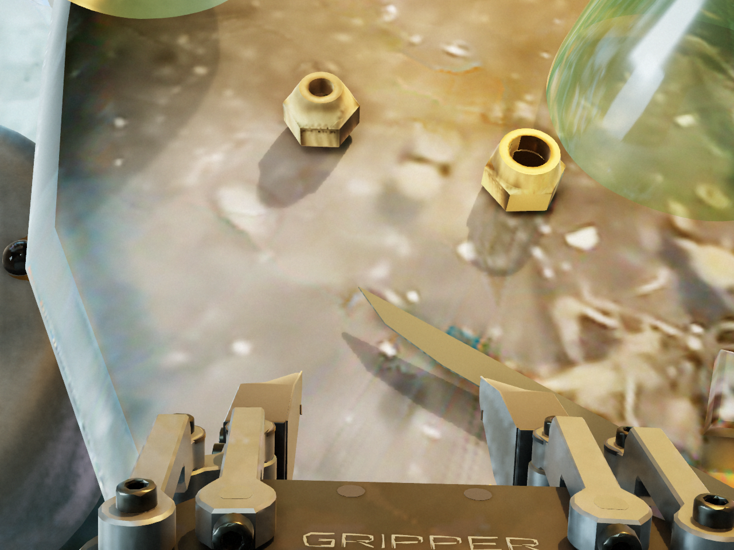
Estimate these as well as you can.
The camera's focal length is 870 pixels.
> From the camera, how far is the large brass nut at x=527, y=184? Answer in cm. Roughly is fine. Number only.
30
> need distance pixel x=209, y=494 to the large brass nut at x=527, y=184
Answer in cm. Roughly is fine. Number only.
20
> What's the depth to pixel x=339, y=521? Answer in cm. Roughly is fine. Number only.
13
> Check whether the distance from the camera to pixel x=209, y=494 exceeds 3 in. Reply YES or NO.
YES
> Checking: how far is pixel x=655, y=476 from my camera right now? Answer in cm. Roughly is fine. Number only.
14
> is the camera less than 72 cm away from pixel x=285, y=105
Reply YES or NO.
YES
